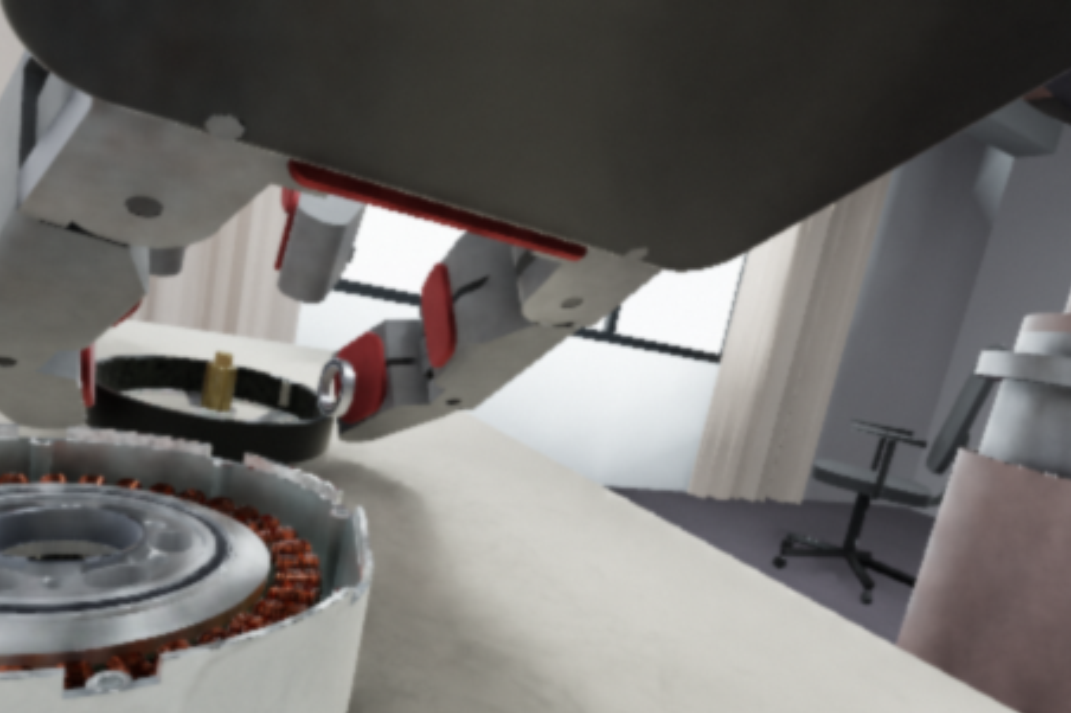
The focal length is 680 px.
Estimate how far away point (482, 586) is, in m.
0.182
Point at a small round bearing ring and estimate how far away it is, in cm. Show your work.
Location: (325, 375)
Endpoints: (336, 358), (336, 416)
Span in the image = 416 - 358 = 58 px
Physical span ≈ 2.1 cm
Depth = focal length × physical span / span in the image = 680 × 2.1 / 58 = 24.6 cm
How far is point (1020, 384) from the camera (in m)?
0.380
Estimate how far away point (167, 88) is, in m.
0.091
